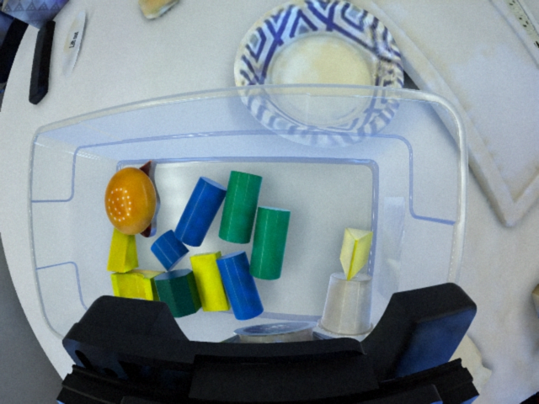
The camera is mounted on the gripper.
Give the along-axis distance from the fingertip plane to the small whitish container. Give it in centimeters.
Answer:
That'd be 3 centimetres.
What's the distance between the gripper's fingertips and the green cylinder at (237,197), in centimeters?
Answer:
Roughly 12 centimetres.
How far are the fingers' ends from the blue toy at (199,214), in centimeters?
Answer:
That's about 12 centimetres.
Whether the orange toy burger is to the gripper's right.
Answer:
No.
need the TCP aimed at the orange toy burger, camera frame up or down?
Answer:
Up, in the camera frame.
How much reach is still needed along the approach axis to get level with the blue cylinder at (245,305), in centimeters?
Answer:
Around 6 centimetres forward.
Does the ray from the fingers go within 2 centimetres of the blue cylinder at (245,305)?
Answer:
No.
